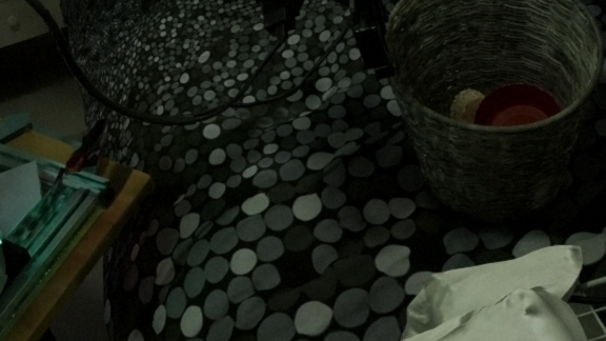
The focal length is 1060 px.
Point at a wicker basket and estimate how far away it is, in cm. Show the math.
Position in the image: (500, 168)
Edge pixels: (405, 125), (604, 49)
Apparent size = √((604 - 405)² + (125 - 49)²) = 213 px
True size ≈ 26.3 cm
Depth = focal length · true size / apparent size = 1060 · 26.3 / 213 = 130.9 cm
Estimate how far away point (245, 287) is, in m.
1.48
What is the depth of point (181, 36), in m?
1.92
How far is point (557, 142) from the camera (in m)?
1.32
